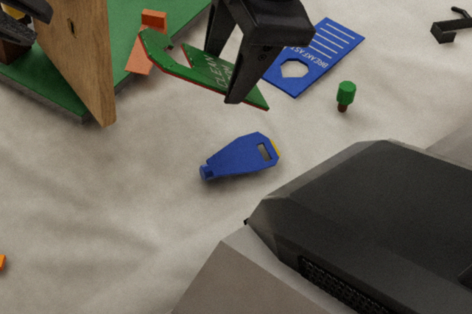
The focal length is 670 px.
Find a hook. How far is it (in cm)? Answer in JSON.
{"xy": [442, 37], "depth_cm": 77.6}
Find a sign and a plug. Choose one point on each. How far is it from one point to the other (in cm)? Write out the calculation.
Sign: at (219, 69), depth ≈ 54.2 cm
Plug: at (349, 94), depth ≈ 67.3 cm
Offset across the image ≈ 13.2 cm
Depth offset = 67.3 − 54.2 = 13.1 cm
Total distance = √(offset across the image² + depth offset²) = √(13.2² + 13.1²) = 18.6 cm
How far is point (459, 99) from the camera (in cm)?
72.3
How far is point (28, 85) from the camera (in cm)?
68.3
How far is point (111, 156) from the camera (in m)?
0.645
